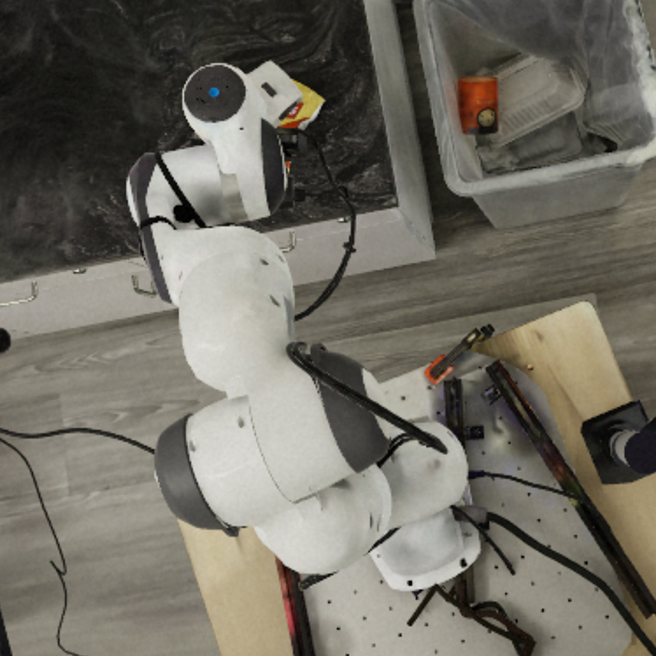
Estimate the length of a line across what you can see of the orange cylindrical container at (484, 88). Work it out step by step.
True span ≈ 11.7 cm
Opposite edges: (477, 75), (477, 134)
Apparent span = 134 − 75 = 59 px
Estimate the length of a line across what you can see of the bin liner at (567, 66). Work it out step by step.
True span ≈ 37.8 cm
Opposite edges: (428, 94), (652, 49)
Apparent span = √((652 − 428)² + (94 − 49)²) = 228 px
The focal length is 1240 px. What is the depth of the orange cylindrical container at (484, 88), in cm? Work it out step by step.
Distance = focal length × true span ÷ apparent span = 1240 × 11.7 ÷ 59 = 245.9 cm
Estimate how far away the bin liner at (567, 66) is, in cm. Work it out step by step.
Distance = focal length × true span ÷ apparent span = 1240 × 37.8 ÷ 228 = 205.6 cm
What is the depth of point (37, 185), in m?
1.947
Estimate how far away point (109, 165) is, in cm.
194.0
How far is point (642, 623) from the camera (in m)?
1.708
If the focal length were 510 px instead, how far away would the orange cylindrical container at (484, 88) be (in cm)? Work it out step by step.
Distance = focal length × true span ÷ apparent span = 510 × 11.7 ÷ 59 = 101.1 cm
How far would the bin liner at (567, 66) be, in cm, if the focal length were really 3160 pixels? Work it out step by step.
Distance = focal length × true span ÷ apparent span = 3160 × 37.8 ÷ 228 = 523.9 cm
